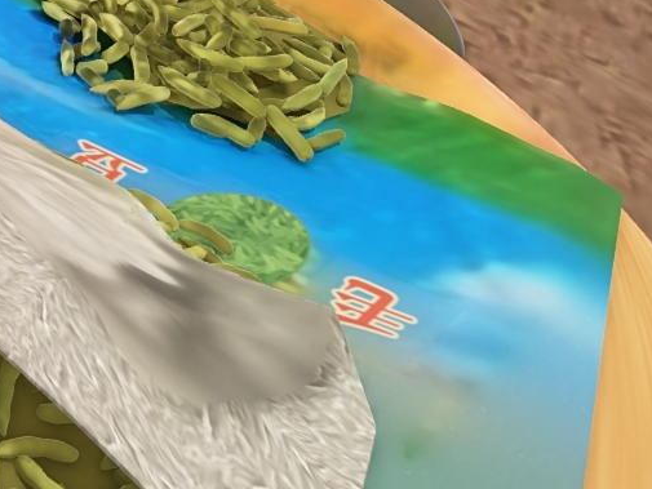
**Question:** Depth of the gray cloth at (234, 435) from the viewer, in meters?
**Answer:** 1.19 m

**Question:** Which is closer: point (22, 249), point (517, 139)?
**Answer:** point (22, 249)

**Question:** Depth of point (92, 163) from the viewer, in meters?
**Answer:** 1.36 m

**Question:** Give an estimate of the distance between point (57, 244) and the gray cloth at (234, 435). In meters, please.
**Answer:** 0.14 m

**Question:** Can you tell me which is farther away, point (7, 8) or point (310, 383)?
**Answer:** point (7, 8)

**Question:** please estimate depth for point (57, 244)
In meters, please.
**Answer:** 1.19 m

